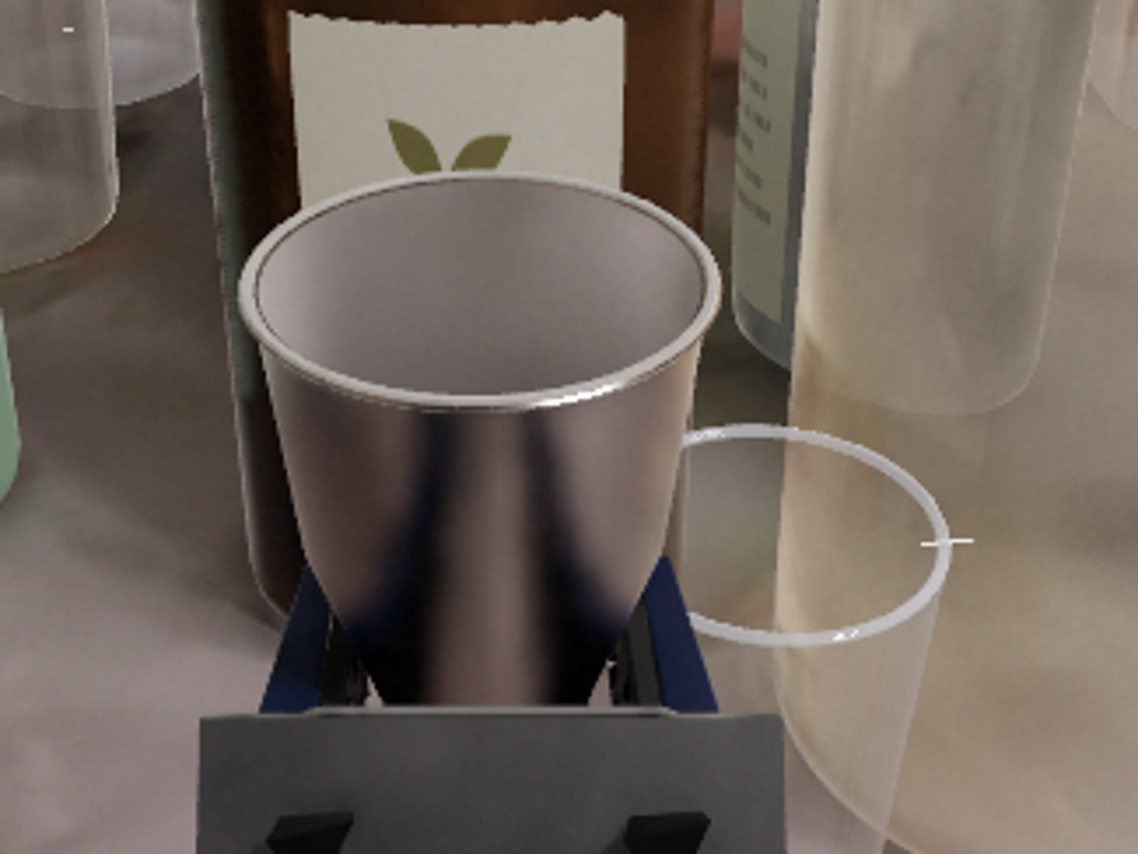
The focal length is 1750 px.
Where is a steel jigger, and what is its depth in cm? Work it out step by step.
Location: (467, 558)
Edges: (280, 439), (681, 439)
Size in the image = 681 − 280 = 401 px
Physical size ≈ 3.5 cm
Distance from the camera = focal length × physical size ÷ size in the image = 1750 × 3.5 ÷ 401 = 15.3 cm
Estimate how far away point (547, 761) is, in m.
0.08
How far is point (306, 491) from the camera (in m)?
0.15
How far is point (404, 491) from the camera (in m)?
0.14
